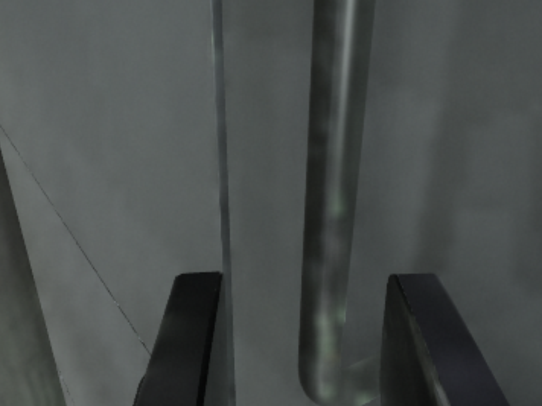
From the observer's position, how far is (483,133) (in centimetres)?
9.1

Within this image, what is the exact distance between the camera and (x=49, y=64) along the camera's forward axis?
0.333 m

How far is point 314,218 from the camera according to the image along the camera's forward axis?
0.083 metres

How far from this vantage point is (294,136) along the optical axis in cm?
13.8

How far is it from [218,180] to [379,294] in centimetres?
7.2

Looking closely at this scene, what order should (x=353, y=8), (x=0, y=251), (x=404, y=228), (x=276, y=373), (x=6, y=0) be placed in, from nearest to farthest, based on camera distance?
1. (x=353, y=8)
2. (x=404, y=228)
3. (x=276, y=373)
4. (x=6, y=0)
5. (x=0, y=251)

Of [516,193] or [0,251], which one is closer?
[516,193]

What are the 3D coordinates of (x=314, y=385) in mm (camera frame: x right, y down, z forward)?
(8, 32, 99)

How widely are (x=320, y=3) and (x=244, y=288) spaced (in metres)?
0.130

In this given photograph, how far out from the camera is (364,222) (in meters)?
0.123

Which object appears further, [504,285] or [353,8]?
[504,285]

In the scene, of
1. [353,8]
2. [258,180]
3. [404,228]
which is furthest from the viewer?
[258,180]

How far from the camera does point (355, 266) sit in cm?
13.1

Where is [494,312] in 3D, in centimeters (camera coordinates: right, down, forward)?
(3.9, 1.9, 9.9)

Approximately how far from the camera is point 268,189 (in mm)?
155

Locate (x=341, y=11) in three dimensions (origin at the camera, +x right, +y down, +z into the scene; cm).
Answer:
(0.8, -2.3, 6.8)

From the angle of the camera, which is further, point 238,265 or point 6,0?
point 6,0

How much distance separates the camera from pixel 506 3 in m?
0.082

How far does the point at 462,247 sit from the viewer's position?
101 mm

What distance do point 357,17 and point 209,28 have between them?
0.311 feet

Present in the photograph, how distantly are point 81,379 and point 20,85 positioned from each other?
0.347 meters
